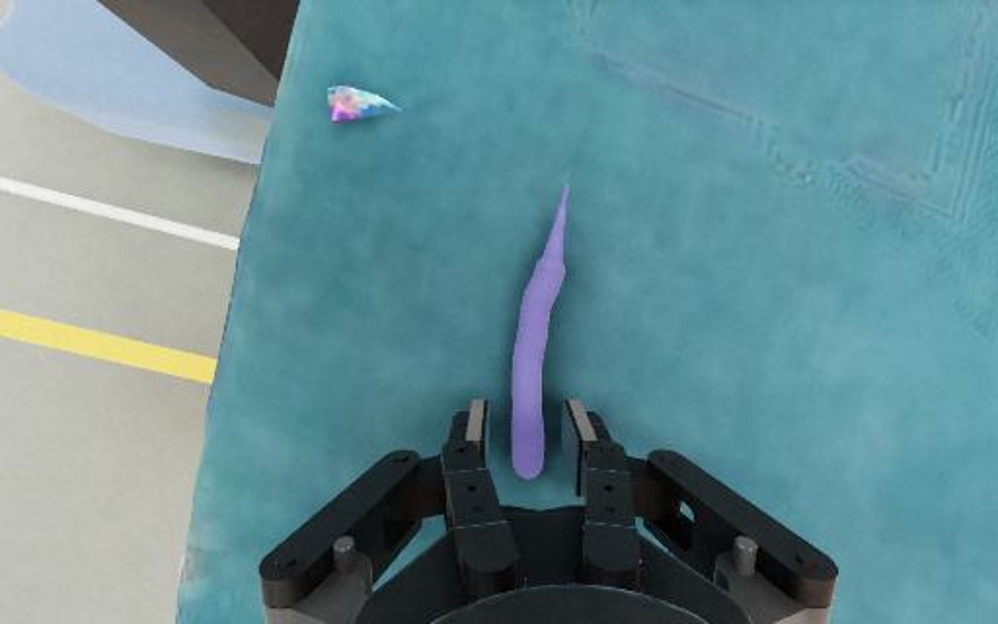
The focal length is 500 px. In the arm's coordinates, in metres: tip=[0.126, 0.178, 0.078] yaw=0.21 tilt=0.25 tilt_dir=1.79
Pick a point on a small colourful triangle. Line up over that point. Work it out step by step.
Small colourful triangle: pixel (340, 106)
Spot straight below the gripper: (524, 421)
Gap right in the image ≈ -0.080 m
Gap up in the image ≈ 0.135 m
Image right, in the arm's axes = (cos(yaw), sin(yaw)) = (cos(0.21), sin(0.21)) = (0.978, 0.208)
Image up, in the arm's axes = (-sin(yaw), cos(yaw)) = (-0.208, 0.978)
Move = gap right × image right + gap up × image up = -0.080 × (0.978, 0.208) + 0.135 × (-0.208, 0.978) = (-0.106, 0.115) m
Target = tip + move = (0.126, 0.178) + (-0.106, 0.115) = (0.020, 0.293) m
Length of the move = √((-0.106)² + 0.115²) = 0.156 m
Lined up already (within 0.02 m)? 0.156 ≥ 0.02, so no
